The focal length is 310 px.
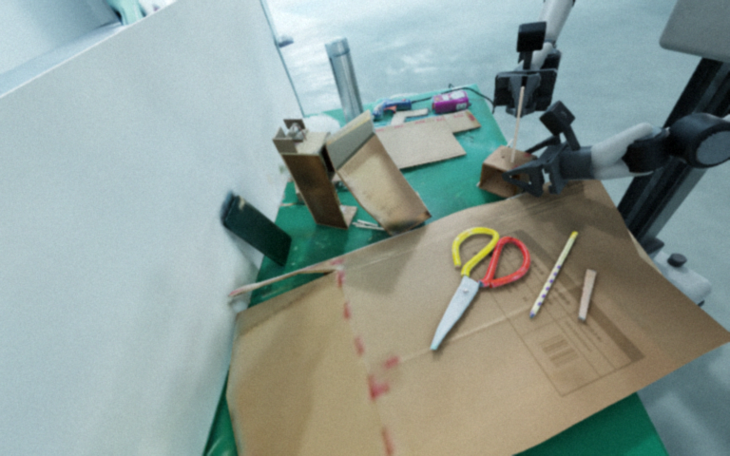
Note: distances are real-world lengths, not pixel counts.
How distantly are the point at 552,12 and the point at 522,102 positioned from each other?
0.314 meters

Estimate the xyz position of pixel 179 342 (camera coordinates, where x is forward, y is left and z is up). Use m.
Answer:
(0.415, 0.250, -0.154)

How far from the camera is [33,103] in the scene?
28.6cm

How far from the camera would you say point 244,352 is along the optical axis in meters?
0.496

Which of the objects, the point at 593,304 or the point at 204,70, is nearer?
the point at 593,304

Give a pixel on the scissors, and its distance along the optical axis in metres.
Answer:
(468, 284), 0.462 metres

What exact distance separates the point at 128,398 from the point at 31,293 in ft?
0.500

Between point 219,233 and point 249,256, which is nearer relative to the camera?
point 219,233

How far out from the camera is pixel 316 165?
0.548 meters

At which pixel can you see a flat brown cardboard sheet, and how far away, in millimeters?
(408, 142), 824 millimeters

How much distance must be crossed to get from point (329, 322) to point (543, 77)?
1.883 feet

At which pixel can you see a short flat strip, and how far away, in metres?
(585,306), 0.421 metres

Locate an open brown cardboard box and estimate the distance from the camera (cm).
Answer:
(373,166), 49.9 cm

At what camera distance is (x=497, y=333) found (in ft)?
1.367

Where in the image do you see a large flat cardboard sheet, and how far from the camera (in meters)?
(510, 379), 0.378 meters

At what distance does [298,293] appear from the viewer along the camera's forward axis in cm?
52.7

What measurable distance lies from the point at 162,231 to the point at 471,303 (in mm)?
440

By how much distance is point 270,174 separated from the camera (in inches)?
29.15

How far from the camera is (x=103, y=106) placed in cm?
35.1

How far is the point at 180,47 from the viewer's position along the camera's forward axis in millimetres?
486

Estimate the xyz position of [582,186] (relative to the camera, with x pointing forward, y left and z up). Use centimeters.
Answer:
(57.8, -40.7, 7.8)

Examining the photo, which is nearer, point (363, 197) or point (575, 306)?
point (575, 306)

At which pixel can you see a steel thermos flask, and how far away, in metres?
[349, 80], 0.872 metres
